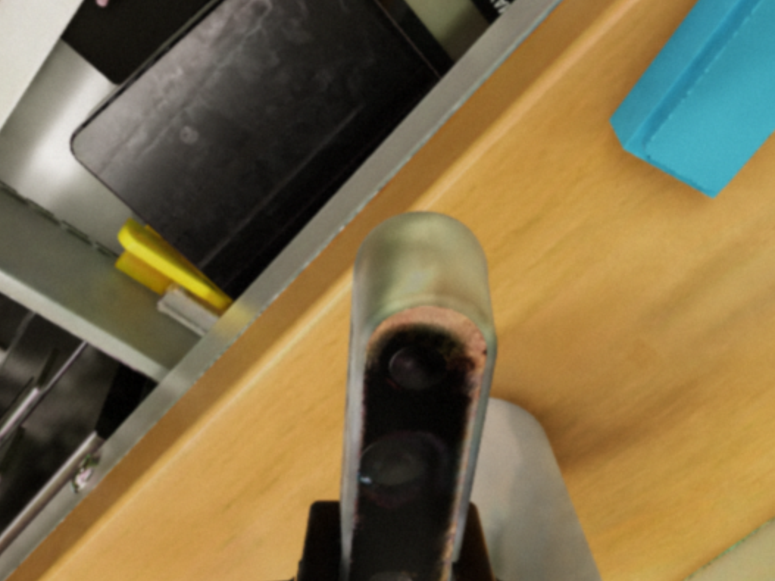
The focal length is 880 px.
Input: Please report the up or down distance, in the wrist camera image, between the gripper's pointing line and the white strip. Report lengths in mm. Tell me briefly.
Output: 96 millimeters up.
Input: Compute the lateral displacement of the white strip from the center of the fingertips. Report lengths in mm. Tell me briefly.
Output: Maybe 155 millimeters to the left.
